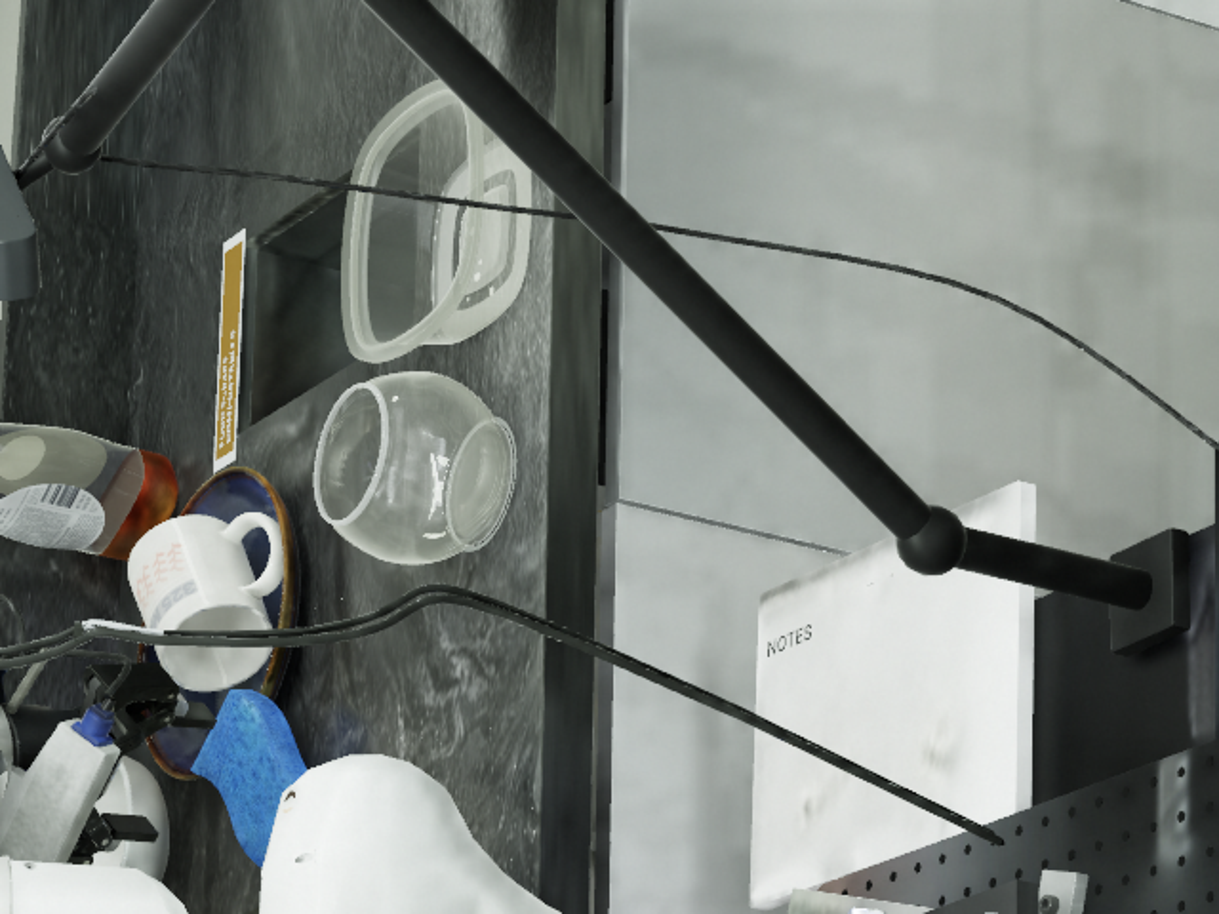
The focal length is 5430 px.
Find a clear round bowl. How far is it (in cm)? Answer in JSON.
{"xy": [399, 494], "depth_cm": 342.6}
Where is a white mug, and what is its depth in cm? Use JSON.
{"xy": [183, 576], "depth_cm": 368.7}
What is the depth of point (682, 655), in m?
3.468
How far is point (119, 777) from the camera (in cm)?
382.7
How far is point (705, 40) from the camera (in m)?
3.624
